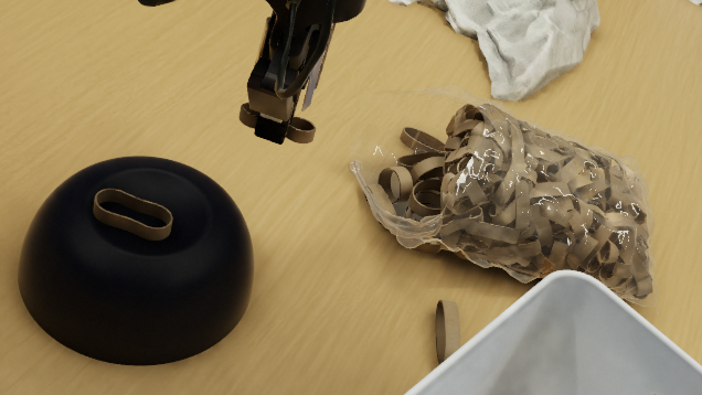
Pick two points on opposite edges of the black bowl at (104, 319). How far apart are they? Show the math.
Physical size ≈ 16.2 cm
Opposite edges: (19, 260), (254, 260)
Size in the image = 254 - 19 = 235 px
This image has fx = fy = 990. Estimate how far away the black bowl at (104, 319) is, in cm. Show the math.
Depth = focal length × physical size / size in the image = 990 × 16.2 / 235 = 68.2 cm
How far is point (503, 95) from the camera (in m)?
1.035
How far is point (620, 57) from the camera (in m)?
1.171
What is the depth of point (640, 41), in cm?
121.3
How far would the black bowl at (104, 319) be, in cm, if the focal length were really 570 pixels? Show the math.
Depth = focal length × physical size / size in the image = 570 × 16.2 / 235 = 39.3 cm
